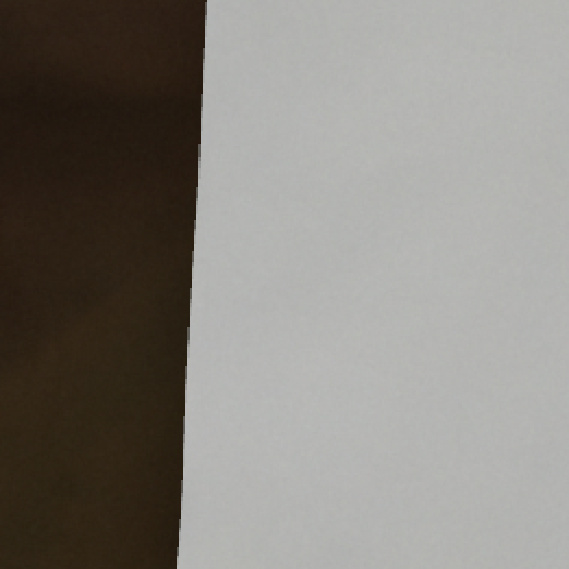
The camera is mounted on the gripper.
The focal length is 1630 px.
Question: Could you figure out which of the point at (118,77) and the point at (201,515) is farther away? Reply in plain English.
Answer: That's the point at (118,77).

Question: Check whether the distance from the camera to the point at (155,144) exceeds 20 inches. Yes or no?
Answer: No

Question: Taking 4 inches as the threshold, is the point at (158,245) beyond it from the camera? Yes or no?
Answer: Yes

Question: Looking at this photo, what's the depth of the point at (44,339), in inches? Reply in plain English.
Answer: That's 8.6 inches.

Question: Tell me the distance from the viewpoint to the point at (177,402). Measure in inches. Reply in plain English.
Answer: About 8.4 inches.

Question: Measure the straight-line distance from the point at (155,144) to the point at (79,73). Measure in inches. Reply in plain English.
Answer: About 0.7 inches apart.

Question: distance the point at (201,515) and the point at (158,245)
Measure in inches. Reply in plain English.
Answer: It comes to 3.1 inches.

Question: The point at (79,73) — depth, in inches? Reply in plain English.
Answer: I'd say 9.5 inches.

